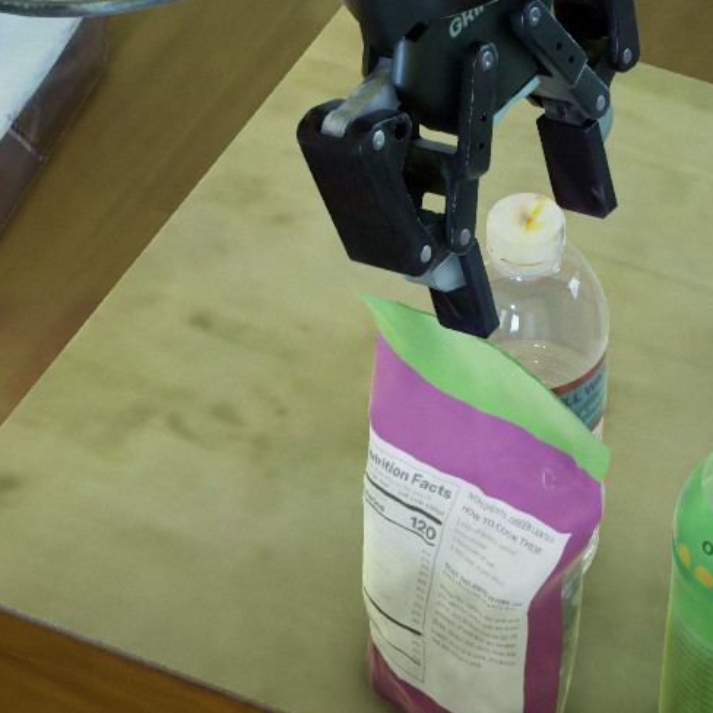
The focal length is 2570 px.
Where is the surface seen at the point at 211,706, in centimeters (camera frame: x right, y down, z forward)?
(-4.8, 11.6, 85.4)

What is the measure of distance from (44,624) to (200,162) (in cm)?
171.5

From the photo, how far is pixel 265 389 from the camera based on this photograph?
1.159m

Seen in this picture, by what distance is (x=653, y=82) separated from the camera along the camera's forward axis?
1292 millimetres

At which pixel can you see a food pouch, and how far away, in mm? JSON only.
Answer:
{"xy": [482, 506], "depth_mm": 928}

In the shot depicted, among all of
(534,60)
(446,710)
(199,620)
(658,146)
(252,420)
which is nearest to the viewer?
(534,60)

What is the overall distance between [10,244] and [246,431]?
1402 millimetres

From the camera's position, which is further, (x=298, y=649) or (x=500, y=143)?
(x=500, y=143)

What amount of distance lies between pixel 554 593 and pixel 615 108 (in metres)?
0.398

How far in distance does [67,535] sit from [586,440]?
30.9 centimetres

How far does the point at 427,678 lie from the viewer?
1004 millimetres

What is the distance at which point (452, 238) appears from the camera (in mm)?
804

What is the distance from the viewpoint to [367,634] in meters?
1.063

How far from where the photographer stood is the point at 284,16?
2.725 metres

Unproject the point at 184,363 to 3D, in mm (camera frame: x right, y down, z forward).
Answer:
(-78, 3, 1172)

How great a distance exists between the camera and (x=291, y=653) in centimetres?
105.8

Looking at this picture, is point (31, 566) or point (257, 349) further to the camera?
point (257, 349)

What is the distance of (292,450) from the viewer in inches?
44.63
